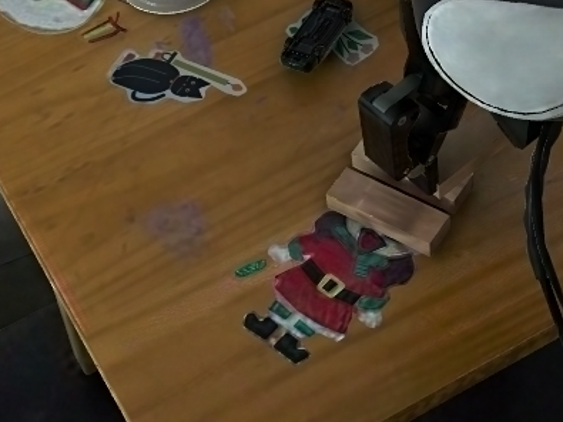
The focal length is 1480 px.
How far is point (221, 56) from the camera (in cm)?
103.0
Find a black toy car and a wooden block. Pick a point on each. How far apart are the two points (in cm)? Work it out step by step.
Black toy car: pixel (319, 33), depth: about 100.5 cm
Wooden block: pixel (379, 206), depth: about 91.8 cm
Offset across the image: about 11.8 cm
Depth offset = 100.5 - 91.8 = 8.7 cm
Total distance = sqrt(offset across the image^2 + depth offset^2) = sqrt(11.8^2 + 8.7^2) = 14.7 cm
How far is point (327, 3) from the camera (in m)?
1.024
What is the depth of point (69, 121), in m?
1.013
